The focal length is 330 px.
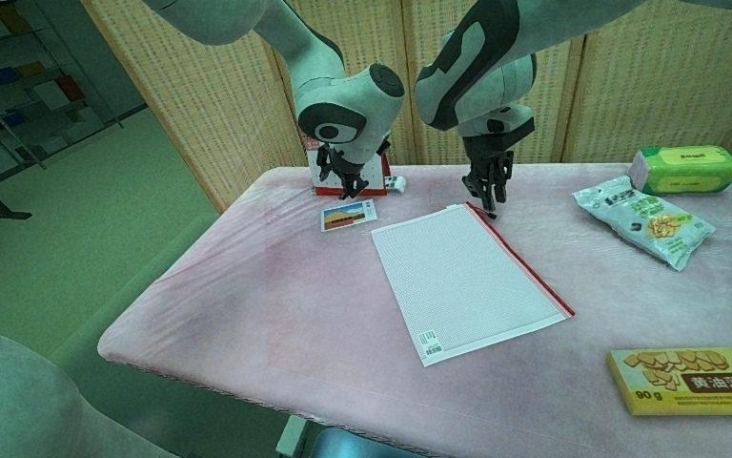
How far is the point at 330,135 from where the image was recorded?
0.538 meters

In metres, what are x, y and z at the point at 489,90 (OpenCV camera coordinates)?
(0.176, -0.198, 0.464)

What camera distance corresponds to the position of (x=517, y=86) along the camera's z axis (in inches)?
18.54

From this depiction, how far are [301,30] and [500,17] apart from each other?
31.8 cm

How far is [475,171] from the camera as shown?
63.6cm

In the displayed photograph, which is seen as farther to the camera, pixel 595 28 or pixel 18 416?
pixel 595 28

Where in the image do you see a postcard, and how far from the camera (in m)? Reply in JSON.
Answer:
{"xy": [353, 210], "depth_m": 0.843}

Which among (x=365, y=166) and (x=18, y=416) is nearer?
(x=18, y=416)

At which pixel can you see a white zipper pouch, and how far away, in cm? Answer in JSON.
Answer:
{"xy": [440, 290], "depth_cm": 59.3}

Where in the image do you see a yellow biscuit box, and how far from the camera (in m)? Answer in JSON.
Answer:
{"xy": [669, 386], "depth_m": 0.396}

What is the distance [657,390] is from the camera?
395 mm

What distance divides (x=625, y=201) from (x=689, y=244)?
0.115 m

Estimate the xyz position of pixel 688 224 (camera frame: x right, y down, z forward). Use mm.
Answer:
(549, -7, 554)

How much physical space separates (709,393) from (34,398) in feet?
2.025

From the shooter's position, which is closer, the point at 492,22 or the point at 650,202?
the point at 492,22

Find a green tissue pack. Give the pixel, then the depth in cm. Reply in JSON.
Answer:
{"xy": [660, 165], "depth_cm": 65.0}

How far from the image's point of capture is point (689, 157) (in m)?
0.645

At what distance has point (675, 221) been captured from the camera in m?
0.559

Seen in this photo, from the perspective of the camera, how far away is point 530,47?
1.038ft

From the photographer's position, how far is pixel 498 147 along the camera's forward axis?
560mm

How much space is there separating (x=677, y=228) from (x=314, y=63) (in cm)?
66.8
